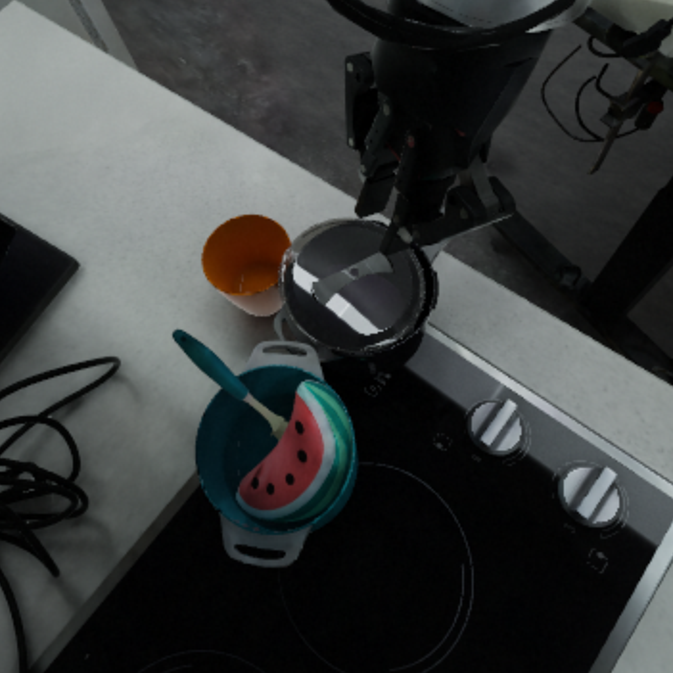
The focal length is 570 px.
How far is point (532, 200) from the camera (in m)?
1.516
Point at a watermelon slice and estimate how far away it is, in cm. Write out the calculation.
Location: (298, 491)
Edge pixels: (270, 521), (341, 404)
Apparent span = √((341 - 270)² + (521 - 404)²) = 137 px
True span ≈ 9.8 cm
Distance from the camera = focal length × true span / apparent span = 570 × 9.8 / 137 = 40.8 cm
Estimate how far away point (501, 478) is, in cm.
43.2
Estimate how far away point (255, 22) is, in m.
2.050
